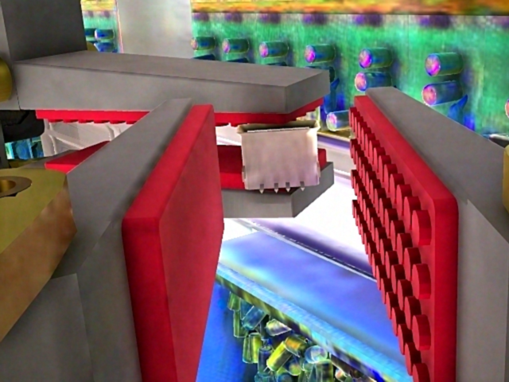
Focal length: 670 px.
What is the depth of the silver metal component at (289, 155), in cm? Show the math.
True size ≈ 1.3 cm
Edges: (242, 159), (317, 154)
Apparent size = sqrt((317 - 242)^2 + (159 - 154)^2) = 75 px
Depth = focal length * true size / apparent size = 670 * 1.3 / 75 = 11.6 cm
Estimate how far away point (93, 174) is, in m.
0.065
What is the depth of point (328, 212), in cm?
25.8
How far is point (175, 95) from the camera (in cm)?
12.4
